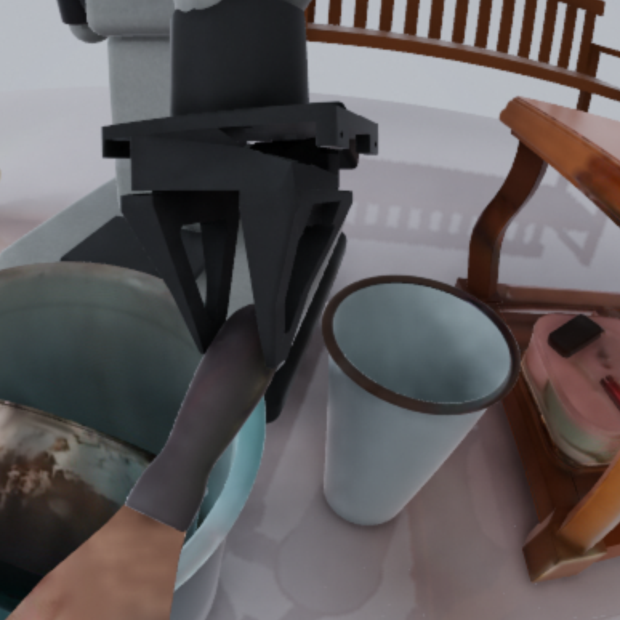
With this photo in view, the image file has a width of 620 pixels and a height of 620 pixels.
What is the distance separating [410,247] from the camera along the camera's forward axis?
3.817 feet

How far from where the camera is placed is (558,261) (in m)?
1.205

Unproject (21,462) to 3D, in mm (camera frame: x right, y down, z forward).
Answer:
(-206, 117, 293)

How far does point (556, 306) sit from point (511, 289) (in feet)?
0.339

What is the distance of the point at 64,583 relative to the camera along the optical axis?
0.467 feet

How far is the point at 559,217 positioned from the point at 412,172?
548mm

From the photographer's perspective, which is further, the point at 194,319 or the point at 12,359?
the point at 12,359

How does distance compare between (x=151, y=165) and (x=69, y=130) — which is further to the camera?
(x=69, y=130)

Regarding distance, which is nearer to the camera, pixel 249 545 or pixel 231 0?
pixel 231 0

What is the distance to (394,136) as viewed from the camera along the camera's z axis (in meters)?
1.974

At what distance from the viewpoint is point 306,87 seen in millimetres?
173

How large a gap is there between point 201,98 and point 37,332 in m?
0.374

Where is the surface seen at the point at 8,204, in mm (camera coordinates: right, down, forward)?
(-855, -297, 1146)

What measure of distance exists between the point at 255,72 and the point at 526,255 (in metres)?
1.221

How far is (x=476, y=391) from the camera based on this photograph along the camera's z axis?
1.611ft

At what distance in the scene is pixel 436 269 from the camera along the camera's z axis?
109.0 centimetres

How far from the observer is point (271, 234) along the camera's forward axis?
157mm
